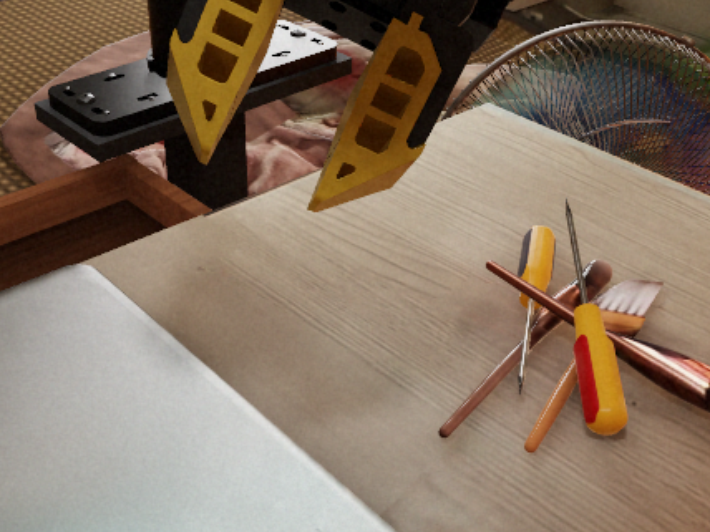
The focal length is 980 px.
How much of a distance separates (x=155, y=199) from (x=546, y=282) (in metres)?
0.267

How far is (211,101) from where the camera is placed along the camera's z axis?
30.1cm

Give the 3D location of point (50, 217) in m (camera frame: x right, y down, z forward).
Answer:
(-0.193, -0.031, 0.613)

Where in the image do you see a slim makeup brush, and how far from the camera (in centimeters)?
[490, 385], 41.3 centimeters

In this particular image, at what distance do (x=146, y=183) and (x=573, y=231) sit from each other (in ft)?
0.922

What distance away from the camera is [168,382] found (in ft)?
1.261

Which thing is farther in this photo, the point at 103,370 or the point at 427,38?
the point at 103,370

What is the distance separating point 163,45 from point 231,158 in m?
0.097

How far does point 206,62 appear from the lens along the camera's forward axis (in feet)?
1.025

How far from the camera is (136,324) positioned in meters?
0.415

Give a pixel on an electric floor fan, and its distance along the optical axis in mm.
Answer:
[606,91], 1062 mm

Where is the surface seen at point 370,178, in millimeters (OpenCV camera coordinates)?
(5, -28, 307)

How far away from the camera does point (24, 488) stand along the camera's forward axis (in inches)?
13.18

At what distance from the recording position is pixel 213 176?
2.254 ft

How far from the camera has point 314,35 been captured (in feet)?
2.341

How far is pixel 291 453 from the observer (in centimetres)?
35.4

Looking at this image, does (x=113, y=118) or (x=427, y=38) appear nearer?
(x=427, y=38)

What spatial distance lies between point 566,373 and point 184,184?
0.362 metres

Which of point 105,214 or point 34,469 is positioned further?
point 105,214
